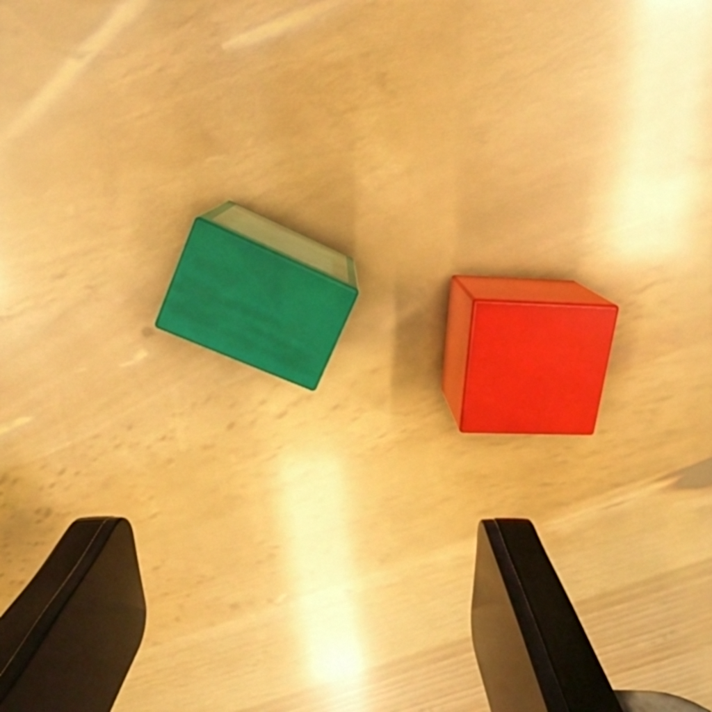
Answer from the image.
Along the camera's viewing axis, the green block at pixel (224, 272) is 12.1 centimeters out.
The depth at the red block at pixel (543, 348) is 14.1 centimeters.
The estimated depth of pixel (688, 81) from the camera is 14.7 centimeters.
Of pixel (710, 87) and pixel (21, 471), the camera is closer to pixel (710, 87).
